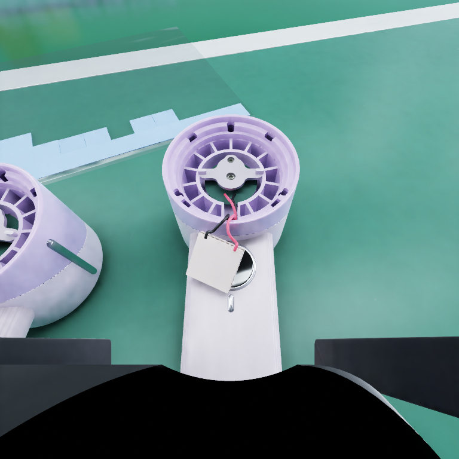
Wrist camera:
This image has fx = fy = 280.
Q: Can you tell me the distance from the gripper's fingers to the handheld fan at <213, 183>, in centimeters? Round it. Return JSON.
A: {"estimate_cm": 9}
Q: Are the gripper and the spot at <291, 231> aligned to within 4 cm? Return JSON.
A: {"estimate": false}
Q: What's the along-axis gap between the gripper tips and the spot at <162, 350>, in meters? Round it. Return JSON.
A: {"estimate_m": 0.05}
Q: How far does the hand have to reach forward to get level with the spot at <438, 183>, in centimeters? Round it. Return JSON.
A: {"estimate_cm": 11}
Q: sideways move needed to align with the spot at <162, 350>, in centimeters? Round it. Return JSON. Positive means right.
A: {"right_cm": -3}
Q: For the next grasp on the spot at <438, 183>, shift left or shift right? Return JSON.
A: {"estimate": "right"}
